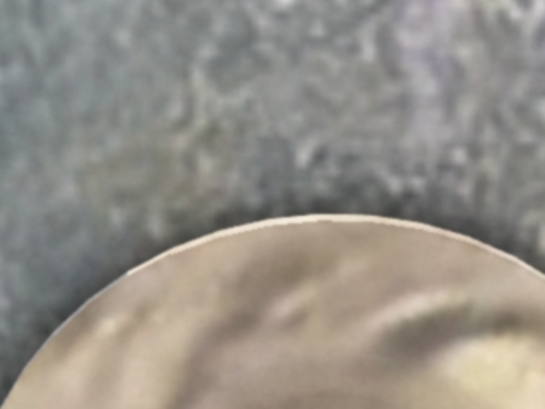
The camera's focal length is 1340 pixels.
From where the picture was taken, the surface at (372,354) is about 176 millimetres away.
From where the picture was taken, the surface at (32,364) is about 175 millimetres away.
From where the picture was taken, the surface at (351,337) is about 175 millimetres away.
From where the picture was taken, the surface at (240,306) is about 173 millimetres away.
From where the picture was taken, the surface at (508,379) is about 176 millimetres away.
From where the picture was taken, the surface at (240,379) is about 179 millimetres away.
